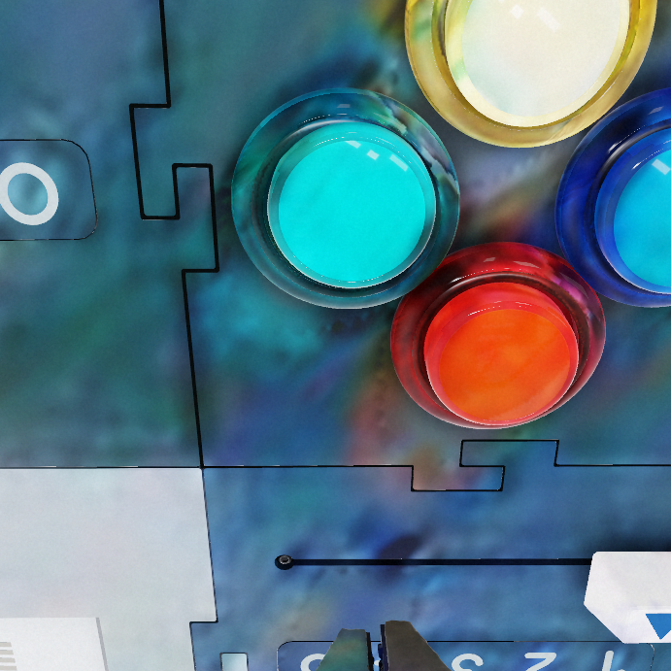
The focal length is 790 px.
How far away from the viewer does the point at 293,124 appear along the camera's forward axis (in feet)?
0.36

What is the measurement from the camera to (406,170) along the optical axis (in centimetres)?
10.8

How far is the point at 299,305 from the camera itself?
126 millimetres

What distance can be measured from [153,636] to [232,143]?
0.10 m

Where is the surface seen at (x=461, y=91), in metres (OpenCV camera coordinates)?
(0.017, -0.032, 0.105)

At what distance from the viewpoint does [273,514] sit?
145mm

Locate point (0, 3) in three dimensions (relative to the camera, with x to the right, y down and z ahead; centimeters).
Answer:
(-4.5, -4.4, 10.6)

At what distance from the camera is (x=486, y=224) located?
121 millimetres

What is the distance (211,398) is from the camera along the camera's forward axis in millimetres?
134

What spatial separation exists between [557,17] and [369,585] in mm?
105

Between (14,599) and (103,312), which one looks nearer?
(103,312)

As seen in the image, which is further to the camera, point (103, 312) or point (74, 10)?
point (103, 312)

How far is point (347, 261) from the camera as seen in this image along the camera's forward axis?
114 mm

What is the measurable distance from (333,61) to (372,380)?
0.168ft

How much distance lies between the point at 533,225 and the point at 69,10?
0.238 ft

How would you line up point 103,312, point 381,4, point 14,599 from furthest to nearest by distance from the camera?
point 14,599 > point 103,312 > point 381,4

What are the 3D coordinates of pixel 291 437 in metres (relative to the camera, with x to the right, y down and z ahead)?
(-0.008, 0.018, 0.138)

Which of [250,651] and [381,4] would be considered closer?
[381,4]

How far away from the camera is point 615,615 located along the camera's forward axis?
140 mm

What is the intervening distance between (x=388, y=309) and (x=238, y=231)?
0.089 feet

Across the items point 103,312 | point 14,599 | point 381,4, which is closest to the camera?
point 381,4

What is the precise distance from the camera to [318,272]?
11.5cm

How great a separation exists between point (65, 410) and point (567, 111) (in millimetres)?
93
